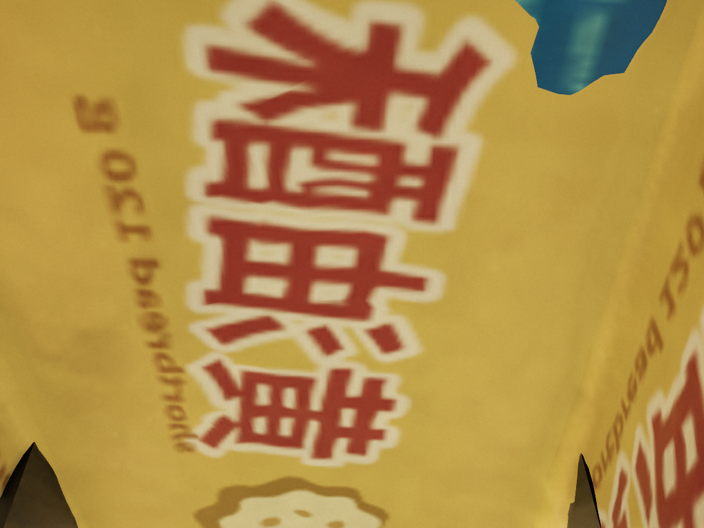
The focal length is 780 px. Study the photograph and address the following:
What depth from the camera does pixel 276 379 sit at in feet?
0.25

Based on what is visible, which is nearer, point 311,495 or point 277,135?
point 277,135

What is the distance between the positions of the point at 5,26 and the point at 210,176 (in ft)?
0.06

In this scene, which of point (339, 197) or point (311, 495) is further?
point (311, 495)

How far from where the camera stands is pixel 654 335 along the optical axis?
0.201 ft

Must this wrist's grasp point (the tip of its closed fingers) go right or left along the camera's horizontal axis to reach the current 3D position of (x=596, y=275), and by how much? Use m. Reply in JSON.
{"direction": "right", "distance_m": 0.026}

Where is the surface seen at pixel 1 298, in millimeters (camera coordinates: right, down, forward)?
(-31, 3, 69)

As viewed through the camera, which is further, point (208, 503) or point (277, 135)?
point (208, 503)

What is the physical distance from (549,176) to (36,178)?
0.131 feet

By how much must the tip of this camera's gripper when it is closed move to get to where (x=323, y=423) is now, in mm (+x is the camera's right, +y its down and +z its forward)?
(2, 3, -19)

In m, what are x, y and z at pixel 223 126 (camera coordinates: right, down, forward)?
(-0.009, -0.010, 0.057)

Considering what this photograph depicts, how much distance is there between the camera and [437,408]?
8.1 cm

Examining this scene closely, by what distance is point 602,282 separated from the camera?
66 mm

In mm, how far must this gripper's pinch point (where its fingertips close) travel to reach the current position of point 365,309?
33

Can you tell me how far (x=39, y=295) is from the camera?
70 millimetres

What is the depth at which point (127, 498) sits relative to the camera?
0.307ft

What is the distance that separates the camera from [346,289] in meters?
0.07

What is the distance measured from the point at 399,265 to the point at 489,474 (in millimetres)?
35

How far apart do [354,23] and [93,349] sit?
0.04 metres

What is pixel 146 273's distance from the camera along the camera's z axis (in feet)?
0.22

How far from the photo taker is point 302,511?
96mm

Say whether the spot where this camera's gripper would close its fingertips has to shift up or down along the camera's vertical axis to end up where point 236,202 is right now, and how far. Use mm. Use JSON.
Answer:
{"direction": "up", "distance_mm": 19}

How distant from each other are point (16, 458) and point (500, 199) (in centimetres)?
5.4

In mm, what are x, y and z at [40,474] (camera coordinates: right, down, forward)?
(-33, 22, 82)
